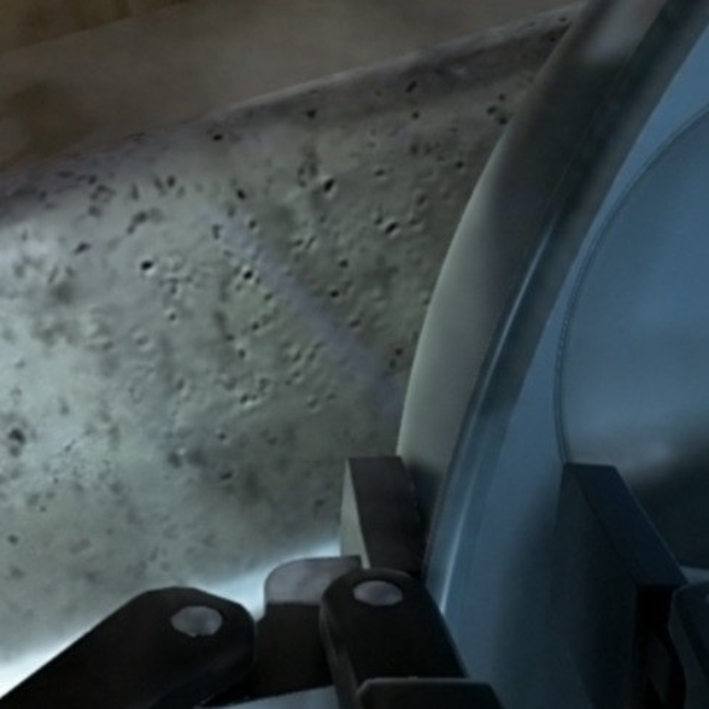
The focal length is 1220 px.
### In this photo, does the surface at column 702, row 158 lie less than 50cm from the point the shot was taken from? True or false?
true

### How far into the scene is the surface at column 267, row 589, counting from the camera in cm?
The camera is 13.4cm from the surface at column 267, row 589.

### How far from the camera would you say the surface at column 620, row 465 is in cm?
Around 28.2cm.

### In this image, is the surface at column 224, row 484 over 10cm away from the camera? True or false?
true

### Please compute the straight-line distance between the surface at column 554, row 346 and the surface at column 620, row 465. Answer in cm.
My estimate is 3.7cm.

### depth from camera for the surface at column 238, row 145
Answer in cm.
Somewhere near 26.9cm.

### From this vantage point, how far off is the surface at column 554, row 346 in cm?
Depth: 26.5cm.

